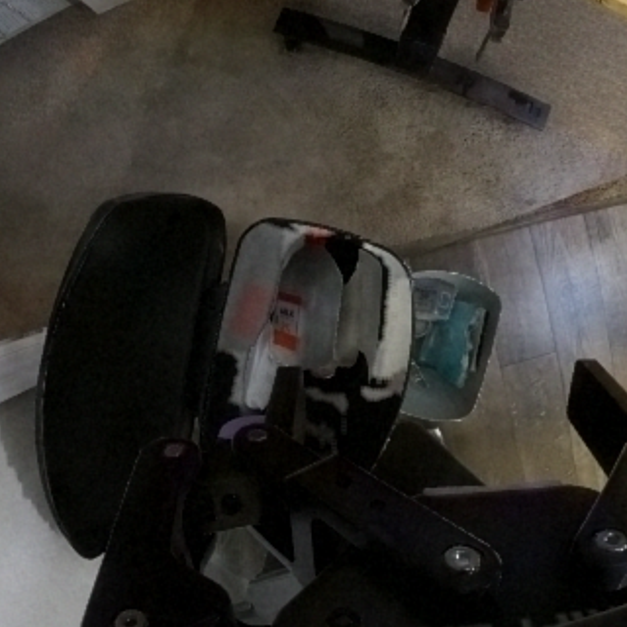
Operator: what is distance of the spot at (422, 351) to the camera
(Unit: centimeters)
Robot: 122.5 centimeters
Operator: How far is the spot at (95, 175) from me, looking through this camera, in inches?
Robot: 50.3 inches
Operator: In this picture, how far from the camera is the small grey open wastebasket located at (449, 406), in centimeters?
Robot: 102.3 centimeters
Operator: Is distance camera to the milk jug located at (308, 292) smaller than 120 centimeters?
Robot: yes
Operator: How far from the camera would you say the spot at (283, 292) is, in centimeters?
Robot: 97.9 centimeters
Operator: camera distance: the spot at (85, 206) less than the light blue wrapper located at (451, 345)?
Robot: no
